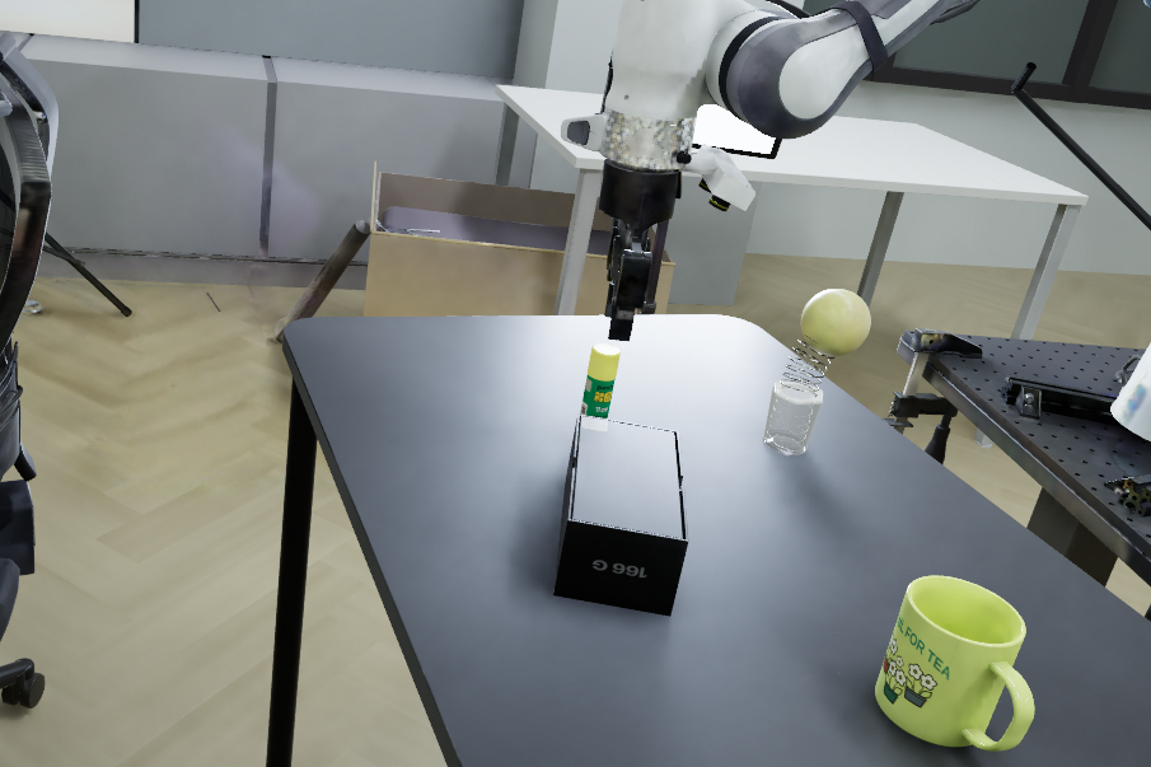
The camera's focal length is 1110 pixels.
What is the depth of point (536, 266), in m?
2.68
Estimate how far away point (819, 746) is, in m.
0.81
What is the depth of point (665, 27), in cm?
98.7
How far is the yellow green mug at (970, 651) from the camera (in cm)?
83.6
